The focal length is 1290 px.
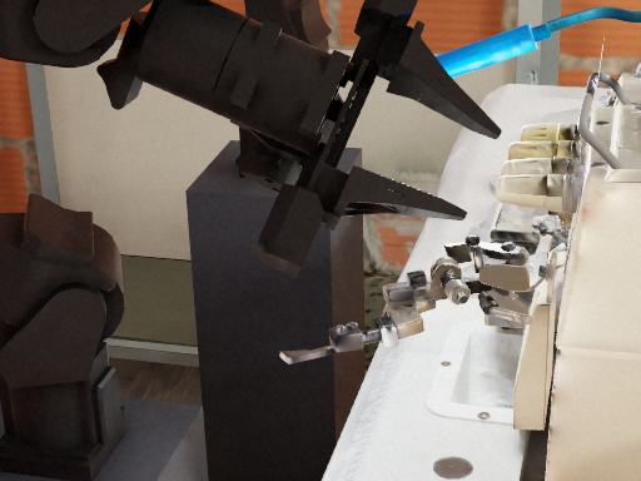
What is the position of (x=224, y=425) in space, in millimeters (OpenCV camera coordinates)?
(-98, 190, 1320)

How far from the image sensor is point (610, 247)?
0.679 m

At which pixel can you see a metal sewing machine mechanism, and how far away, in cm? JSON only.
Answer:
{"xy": [417, 299], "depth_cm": 74.7}

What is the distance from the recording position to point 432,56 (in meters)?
0.713

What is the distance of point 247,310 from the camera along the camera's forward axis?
1.256 metres

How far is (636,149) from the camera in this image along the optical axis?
0.712 meters

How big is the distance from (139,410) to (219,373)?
1.411ft

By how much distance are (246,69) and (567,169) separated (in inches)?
7.59

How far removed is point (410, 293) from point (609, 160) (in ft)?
0.458

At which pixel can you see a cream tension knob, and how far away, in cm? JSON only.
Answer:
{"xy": [510, 191], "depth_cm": 72.2}

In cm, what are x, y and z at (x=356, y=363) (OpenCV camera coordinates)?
(3.8, 13.1, 136.5)

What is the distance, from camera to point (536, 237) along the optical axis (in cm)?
87.4

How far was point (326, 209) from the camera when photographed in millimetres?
701

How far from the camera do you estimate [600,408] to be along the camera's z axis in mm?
687

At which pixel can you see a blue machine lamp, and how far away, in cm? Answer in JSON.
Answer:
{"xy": [476, 54], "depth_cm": 83.6}

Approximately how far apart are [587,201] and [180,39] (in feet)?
0.776

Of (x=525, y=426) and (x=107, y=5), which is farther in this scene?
(x=525, y=426)

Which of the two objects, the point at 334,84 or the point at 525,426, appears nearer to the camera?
the point at 334,84

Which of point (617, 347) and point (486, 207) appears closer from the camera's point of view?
point (617, 347)

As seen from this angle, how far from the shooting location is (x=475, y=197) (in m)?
1.173
